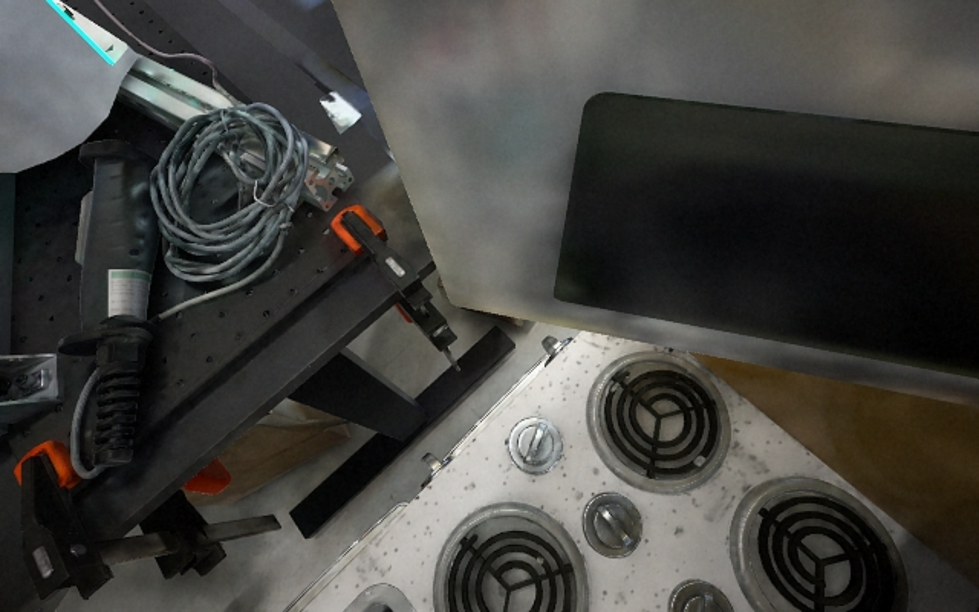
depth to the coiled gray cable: 324 millimeters
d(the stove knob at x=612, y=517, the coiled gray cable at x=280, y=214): 368 millimeters
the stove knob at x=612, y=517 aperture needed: 35 millimeters
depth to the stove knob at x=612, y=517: 377 millimeters
